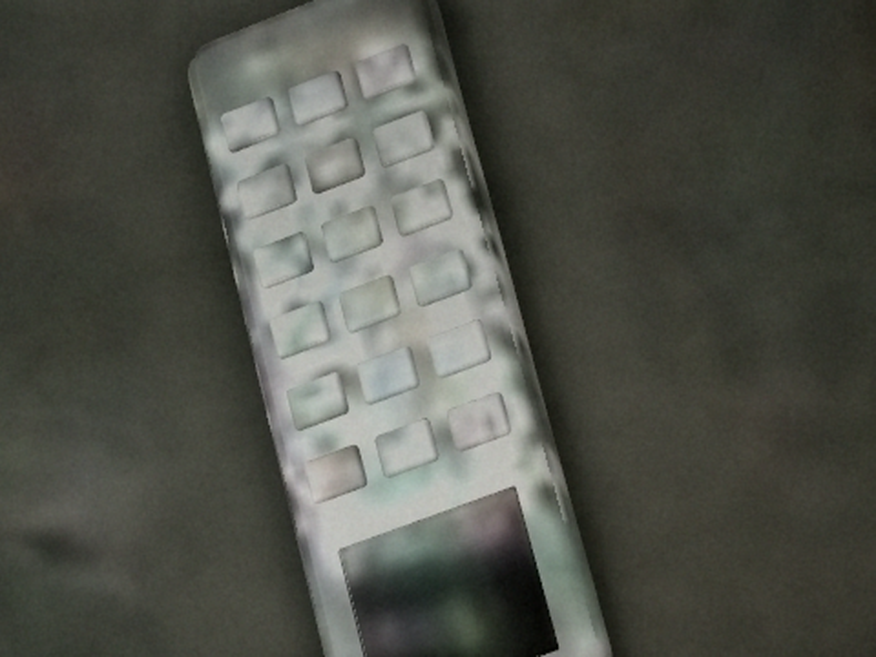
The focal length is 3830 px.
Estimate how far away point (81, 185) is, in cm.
69.2
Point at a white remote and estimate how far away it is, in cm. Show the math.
Location: (440, 473)
Opposite edges: (259, 382), (520, 313)
Size in pixels = sqrt((520 - 259)**2 + (382 - 313)**2) = 270 px
True size ~ 4.7 cm
Depth = focal length * true size / size in pixels = 3830 * 4.7 / 270 = 66.7 cm
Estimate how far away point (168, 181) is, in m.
0.690
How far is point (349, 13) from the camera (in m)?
0.676
